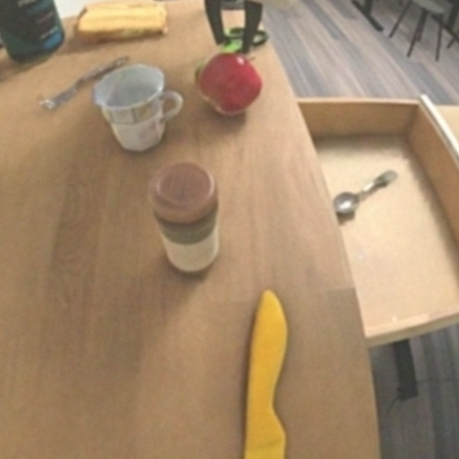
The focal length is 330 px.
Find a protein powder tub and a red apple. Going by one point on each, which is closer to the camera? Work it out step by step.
Protein powder tub: pixel (13, 12), depth ≈ 47.7 cm
Red apple: pixel (225, 72), depth ≈ 36.2 cm
Compare the depths: 36.2 < 47.7
Answer: red apple
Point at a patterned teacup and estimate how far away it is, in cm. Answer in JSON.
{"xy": [122, 88], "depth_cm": 39.0}
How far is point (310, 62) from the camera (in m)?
2.082
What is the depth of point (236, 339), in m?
0.265
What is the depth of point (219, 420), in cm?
22.5
